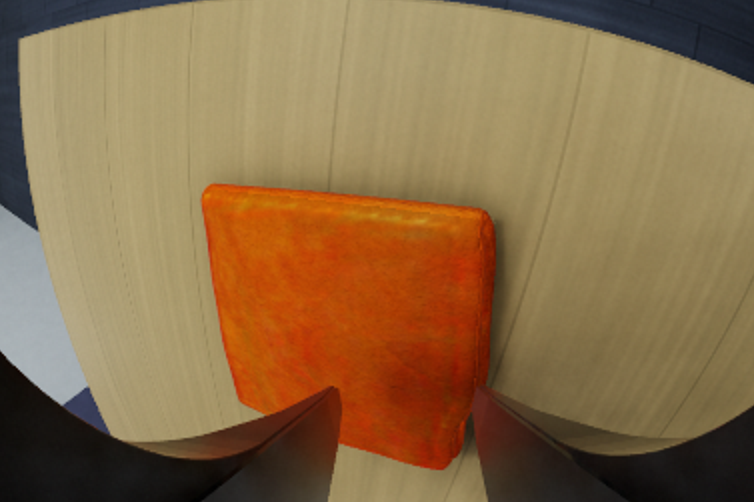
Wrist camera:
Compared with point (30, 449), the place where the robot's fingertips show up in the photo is higher.
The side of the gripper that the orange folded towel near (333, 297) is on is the left.
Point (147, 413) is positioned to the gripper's left.
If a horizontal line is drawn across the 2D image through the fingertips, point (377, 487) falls below it.
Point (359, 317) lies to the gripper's left.
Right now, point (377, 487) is 10.6cm from the gripper tips.
